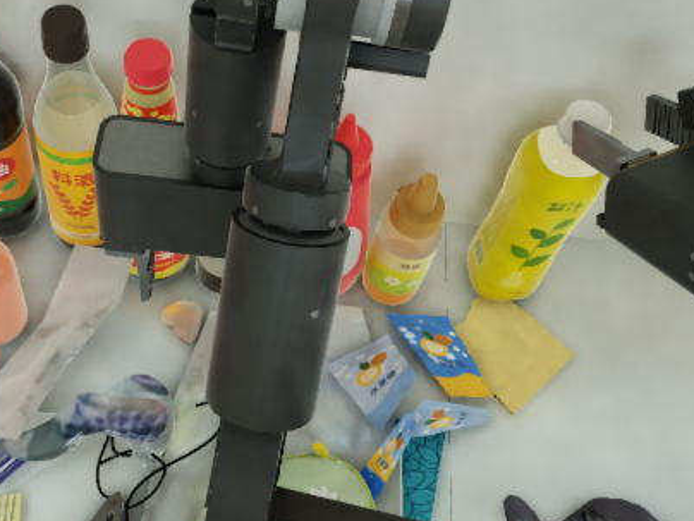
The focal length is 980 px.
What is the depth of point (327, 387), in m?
0.744
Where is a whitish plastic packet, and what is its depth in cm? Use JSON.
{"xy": [81, 282], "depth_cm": 73.9}
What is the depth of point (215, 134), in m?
0.507
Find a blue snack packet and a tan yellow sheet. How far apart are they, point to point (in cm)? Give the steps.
Blue snack packet: at (378, 392), depth ≈ 72.1 cm
Tan yellow sheet: at (538, 355), depth ≈ 78.2 cm
Gap in the image plane ≈ 13.7 cm
Depth gap = 78.2 - 72.1 = 6.1 cm
Straight-line distance = √(gap in the image plane² + depth gap²) = √(13.7² + 6.1²) = 15.0 cm
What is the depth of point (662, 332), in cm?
80.6
